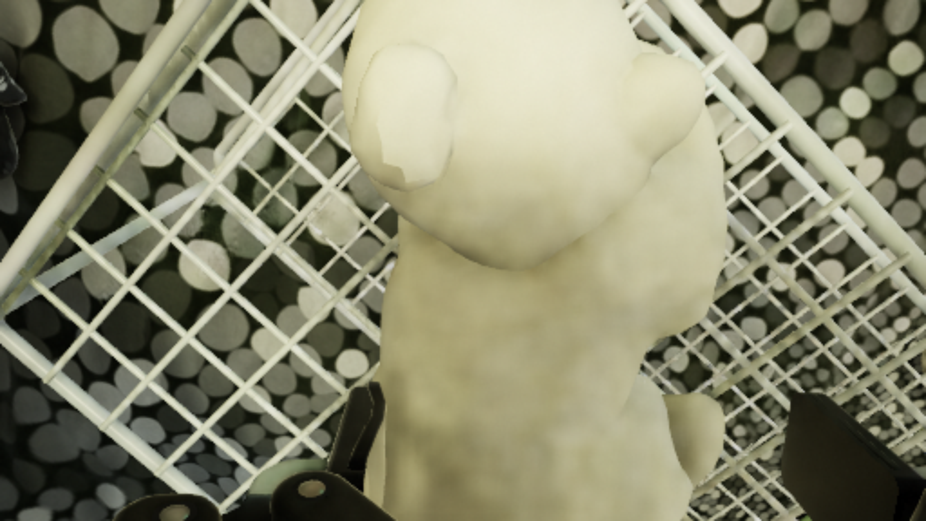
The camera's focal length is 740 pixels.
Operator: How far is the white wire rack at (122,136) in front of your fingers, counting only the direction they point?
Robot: About 0.088 metres.
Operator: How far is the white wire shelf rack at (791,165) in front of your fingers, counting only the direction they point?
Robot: About 0.239 metres.
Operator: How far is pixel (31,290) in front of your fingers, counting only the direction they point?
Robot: About 0.116 metres.
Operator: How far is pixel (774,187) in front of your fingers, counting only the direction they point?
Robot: About 0.380 metres.
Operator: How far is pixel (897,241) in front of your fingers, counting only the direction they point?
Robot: About 0.050 metres.
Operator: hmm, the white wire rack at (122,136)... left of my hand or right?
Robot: Left.
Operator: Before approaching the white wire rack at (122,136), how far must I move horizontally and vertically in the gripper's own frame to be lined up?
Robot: 0.135 metres to the left, then 0.053 metres up.
